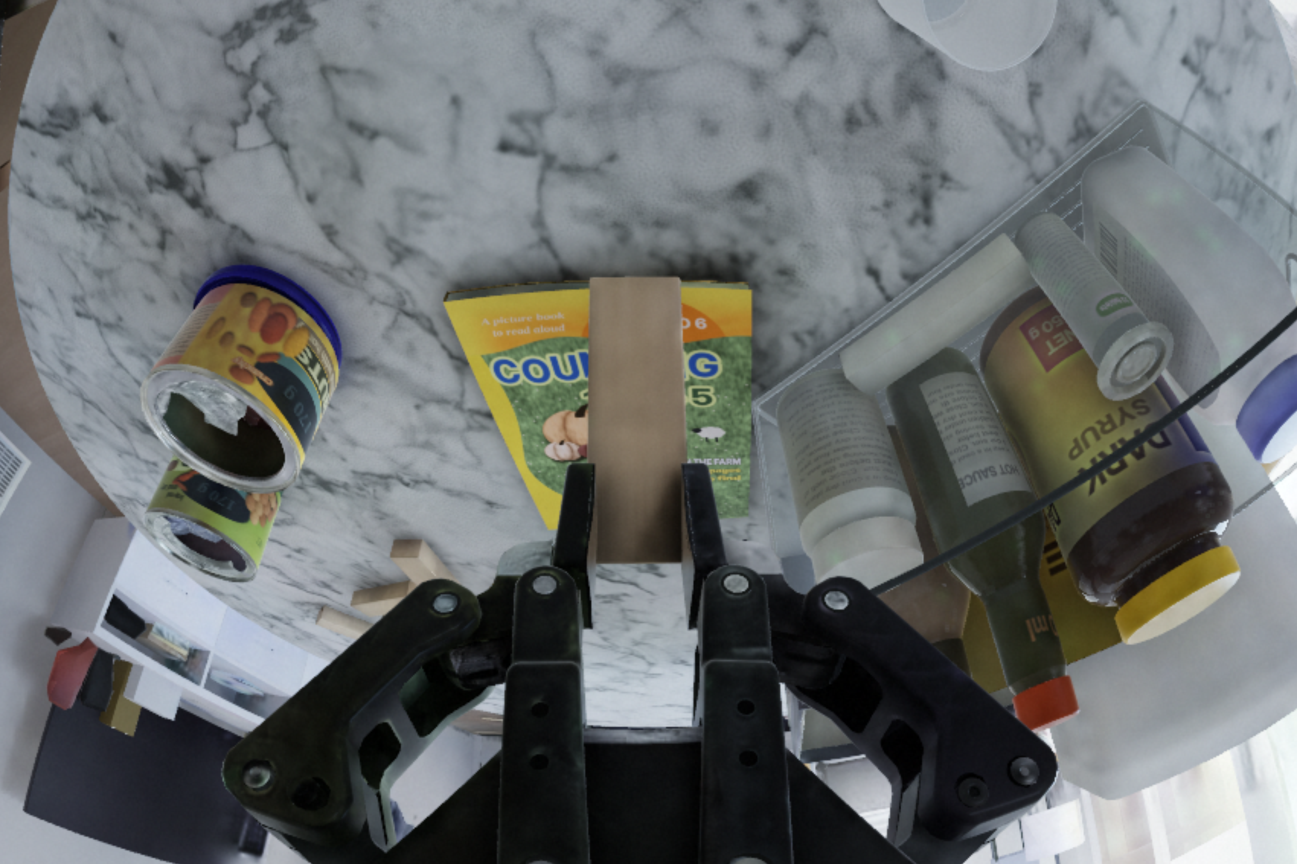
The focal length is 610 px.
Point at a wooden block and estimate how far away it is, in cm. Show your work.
Pixel: (646, 424)
Opposite edges: (637, 277), (637, 563)
Size in the image = 563 − 277 = 286 px
Actual size ≈ 7.5 cm
Depth = focal length × actual size / size in the image = 610 × 7.5 / 286 = 16.0 cm
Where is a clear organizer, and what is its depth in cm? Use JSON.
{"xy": [1053, 320], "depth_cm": 18.3}
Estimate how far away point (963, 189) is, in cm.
22.1
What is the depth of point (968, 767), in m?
0.068
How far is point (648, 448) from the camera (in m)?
0.151
